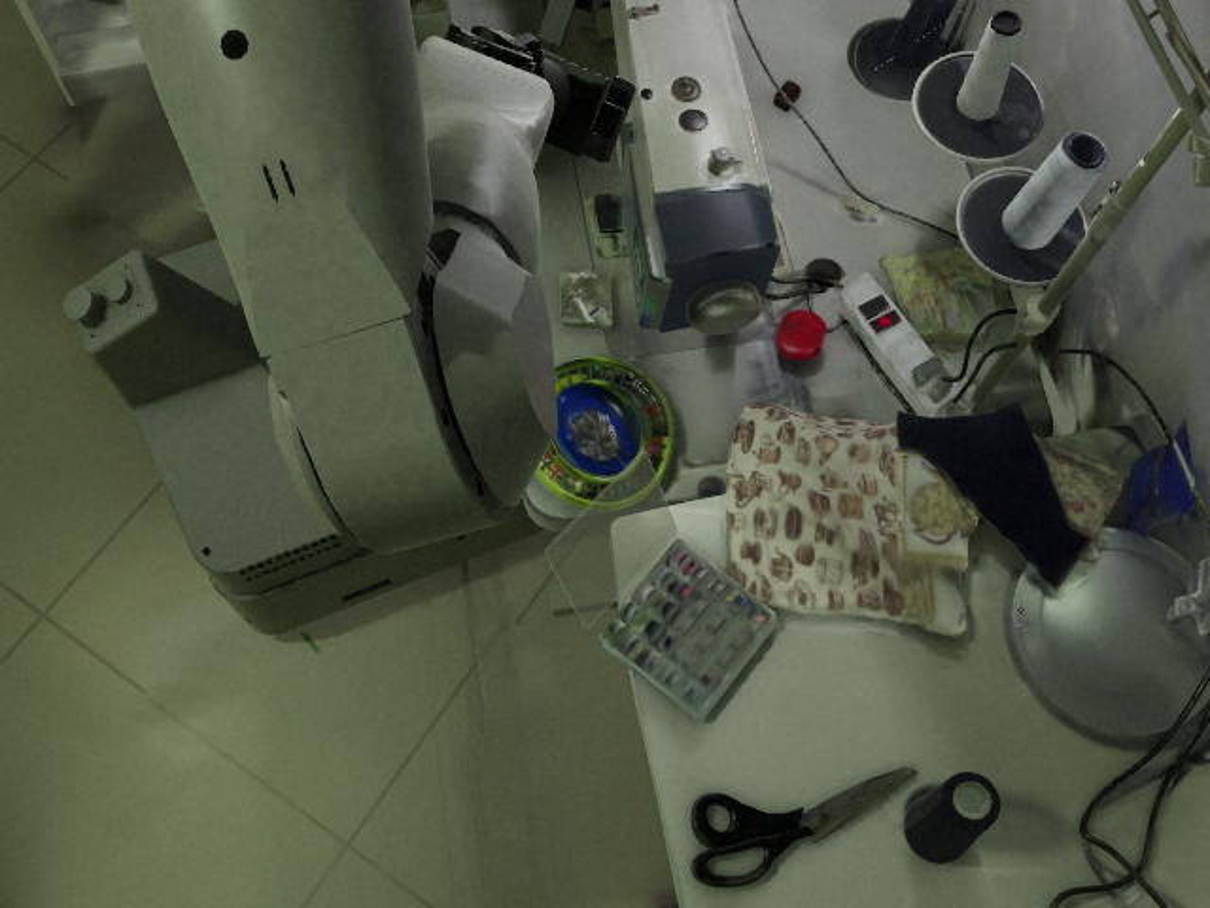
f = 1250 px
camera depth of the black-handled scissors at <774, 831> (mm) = 1035
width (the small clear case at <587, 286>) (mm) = 52
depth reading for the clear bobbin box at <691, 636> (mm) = 1099
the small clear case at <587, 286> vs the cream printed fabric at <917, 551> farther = small clear case
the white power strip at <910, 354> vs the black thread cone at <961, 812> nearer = black thread cone
